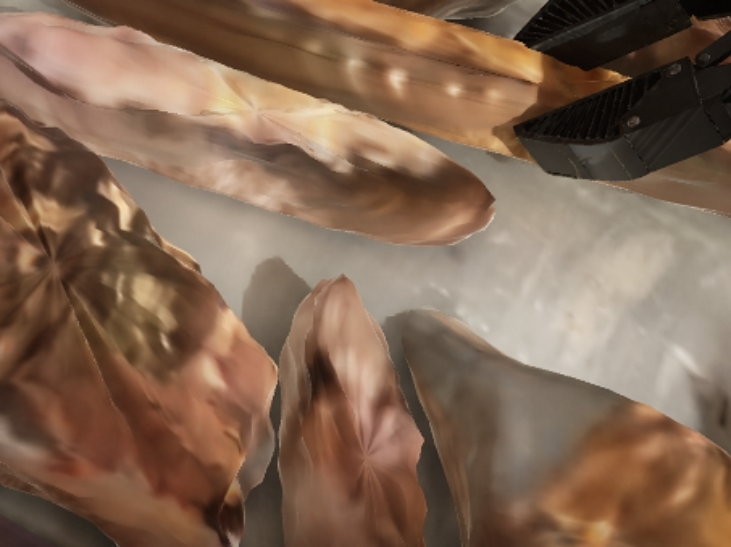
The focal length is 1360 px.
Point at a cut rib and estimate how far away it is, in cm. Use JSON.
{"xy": [401, 184], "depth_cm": 46.7}
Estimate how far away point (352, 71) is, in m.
0.481
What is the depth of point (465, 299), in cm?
49.0
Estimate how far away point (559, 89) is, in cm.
52.2
